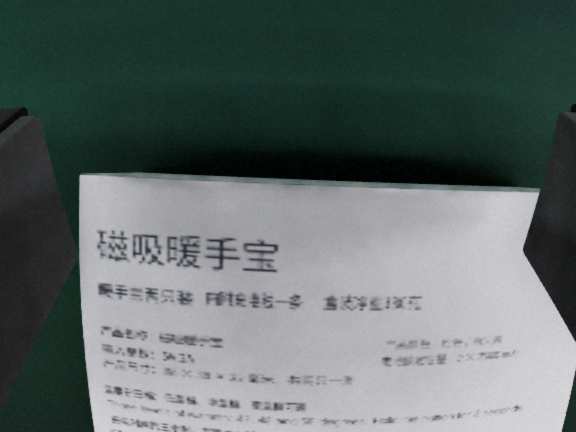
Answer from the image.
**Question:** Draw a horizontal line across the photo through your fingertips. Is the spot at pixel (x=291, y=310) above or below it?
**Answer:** In the photo, the spot at pixel (x=291, y=310) is below the fingertips.

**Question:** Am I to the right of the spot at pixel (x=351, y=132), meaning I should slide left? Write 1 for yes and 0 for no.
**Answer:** 0

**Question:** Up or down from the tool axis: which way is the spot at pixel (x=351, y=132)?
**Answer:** In the gripper frame, pointing straight at the spot at pixel (x=351, y=132) requires the gripper to move down.

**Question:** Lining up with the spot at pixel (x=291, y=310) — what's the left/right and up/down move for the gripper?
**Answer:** In the wrist camera view, aligning the jaws with the spot at pixel (x=291, y=310) takes a move of 2 millimetres to the left and 36 millimetres down.

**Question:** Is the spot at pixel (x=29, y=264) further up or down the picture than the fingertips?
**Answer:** In the picture, the spot at pixel (x=29, y=264) appears further down.

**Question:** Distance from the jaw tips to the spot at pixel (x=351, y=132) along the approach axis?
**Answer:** The approach-axis offset between the TCP and the spot at pixel (x=351, y=132) is 68 millimetres.

